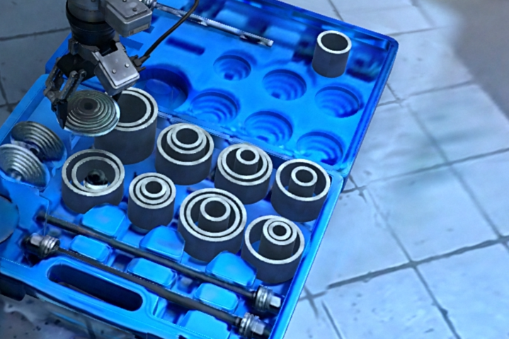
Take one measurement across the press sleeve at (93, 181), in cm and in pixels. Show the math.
True size ≈ 8.4 cm
Edges: (61, 181), (123, 181)
Apparent size = 123 - 61 = 62 px
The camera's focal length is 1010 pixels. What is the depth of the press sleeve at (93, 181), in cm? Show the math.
Depth = focal length × true size / apparent size = 1010 × 8.4 / 62 = 136.8 cm
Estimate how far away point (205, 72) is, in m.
1.615
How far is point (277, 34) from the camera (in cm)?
170.7
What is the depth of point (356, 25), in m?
1.718
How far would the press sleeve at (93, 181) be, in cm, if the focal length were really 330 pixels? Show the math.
Depth = focal length × true size / apparent size = 330 × 8.4 / 62 = 44.7 cm
